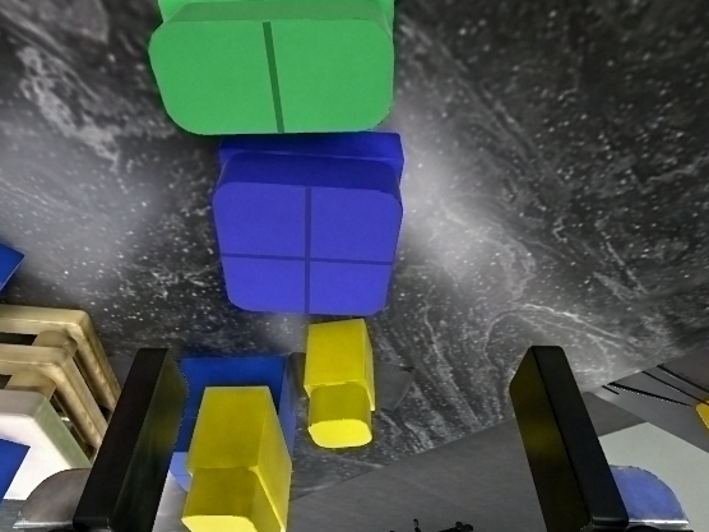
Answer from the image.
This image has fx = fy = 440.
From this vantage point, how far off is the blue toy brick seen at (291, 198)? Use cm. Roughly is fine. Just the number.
13
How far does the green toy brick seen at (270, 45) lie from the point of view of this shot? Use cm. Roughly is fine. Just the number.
10
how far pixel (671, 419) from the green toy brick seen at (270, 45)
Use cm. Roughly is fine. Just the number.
87
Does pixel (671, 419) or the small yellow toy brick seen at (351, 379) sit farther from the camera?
pixel (671, 419)
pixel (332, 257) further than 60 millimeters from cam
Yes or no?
Yes.
